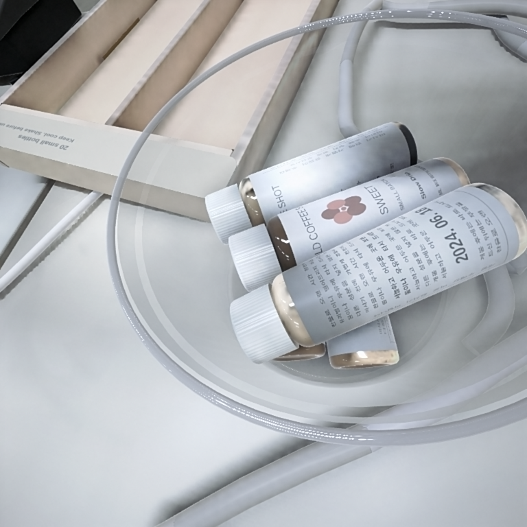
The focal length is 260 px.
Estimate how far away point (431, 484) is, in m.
0.087
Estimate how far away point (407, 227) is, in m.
0.068
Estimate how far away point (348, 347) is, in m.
0.087
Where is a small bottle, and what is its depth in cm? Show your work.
Position in the image: (376, 289)
Opposite edges: (234, 332), (520, 209)
Apparent size = √((520 − 234)² + (332 − 209)²) = 311 px
True size ≈ 7.6 cm
Depth = focal length × true size / apparent size = 260 × 7.6 / 311 = 6.4 cm
